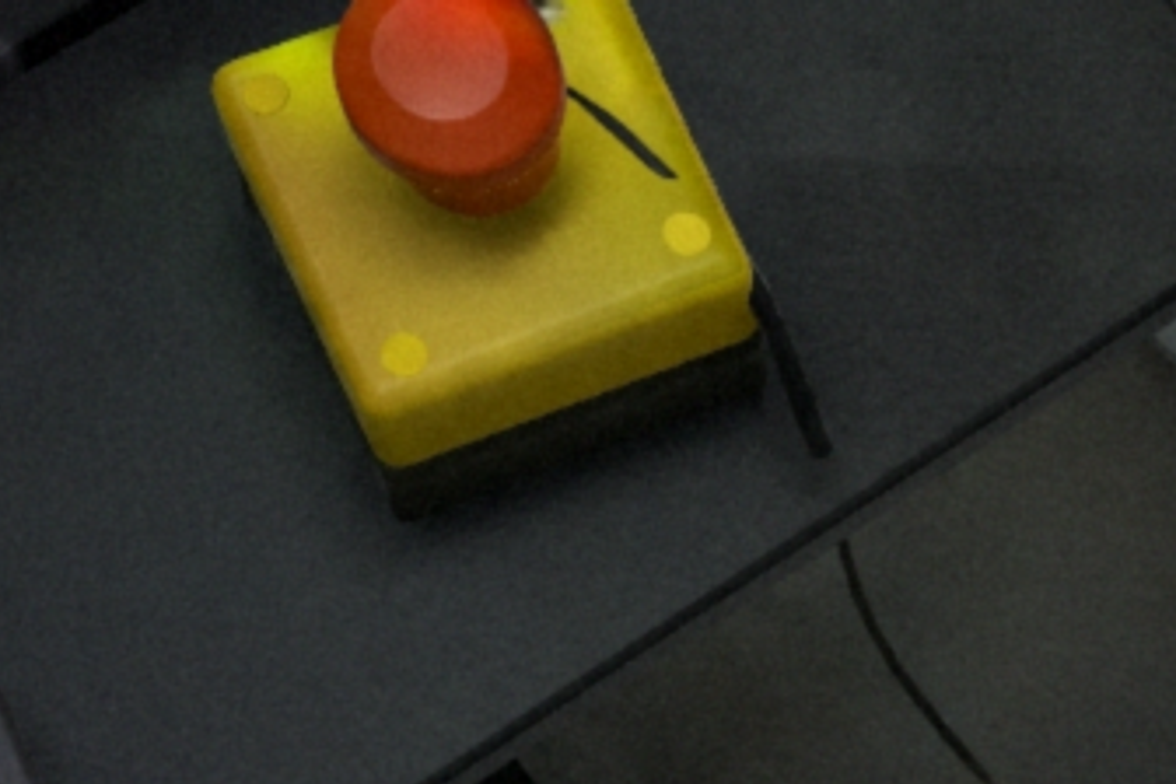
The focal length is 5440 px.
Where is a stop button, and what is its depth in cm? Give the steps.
Pixel: (474, 334)
Endpoints: (301, 315), (689, 134)
Size in the image = sqrt((689 - 301)^2 + (315 - 134)^2) = 428 px
Real size: about 7.5 cm
Distance from the camera = focal length * real size / size in the image = 5440 * 7.5 / 428 = 95.3 cm
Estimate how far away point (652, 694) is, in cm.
177.0
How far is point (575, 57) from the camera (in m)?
0.954
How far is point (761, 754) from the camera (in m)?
1.762
